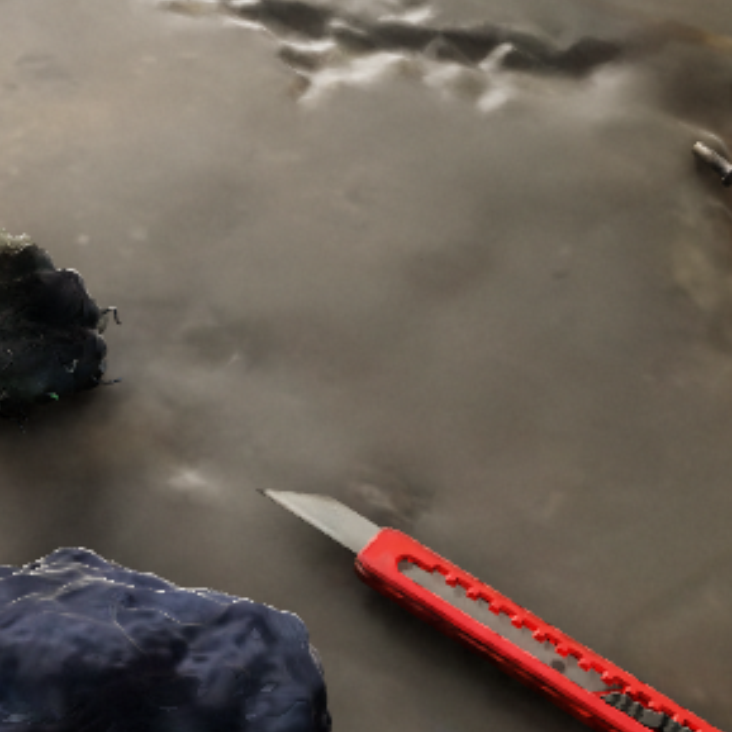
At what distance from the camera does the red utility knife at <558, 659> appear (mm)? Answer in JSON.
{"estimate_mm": 351}
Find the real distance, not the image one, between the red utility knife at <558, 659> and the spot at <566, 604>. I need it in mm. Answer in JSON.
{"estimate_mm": 19}
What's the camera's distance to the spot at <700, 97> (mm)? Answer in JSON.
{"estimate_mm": 479}
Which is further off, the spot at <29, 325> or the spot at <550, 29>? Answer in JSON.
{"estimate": "spot at <550, 29>"}
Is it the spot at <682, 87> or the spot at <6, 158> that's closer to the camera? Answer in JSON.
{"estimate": "spot at <6, 158>"}
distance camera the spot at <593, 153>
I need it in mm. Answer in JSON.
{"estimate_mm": 451}
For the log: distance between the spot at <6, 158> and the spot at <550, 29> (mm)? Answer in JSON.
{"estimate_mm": 162}
